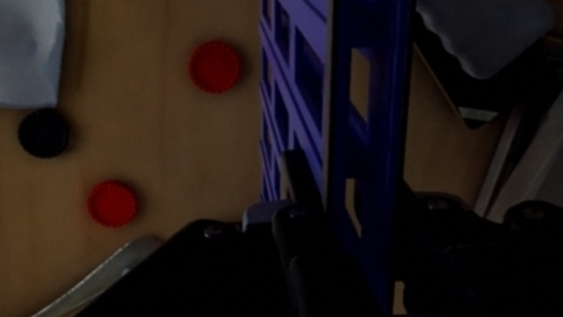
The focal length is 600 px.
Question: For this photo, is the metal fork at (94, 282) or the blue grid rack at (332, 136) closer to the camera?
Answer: Pretty sure it's the blue grid rack.

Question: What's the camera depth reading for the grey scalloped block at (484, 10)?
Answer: 12.9 inches.

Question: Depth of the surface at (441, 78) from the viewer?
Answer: I'd say 14.3 inches.

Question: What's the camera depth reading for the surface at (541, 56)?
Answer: The depth is 15.0 inches.

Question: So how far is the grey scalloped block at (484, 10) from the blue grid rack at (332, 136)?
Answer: Somewhere around 9.3 inches.

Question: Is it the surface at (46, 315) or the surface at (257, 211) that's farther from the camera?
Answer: The surface at (46, 315).

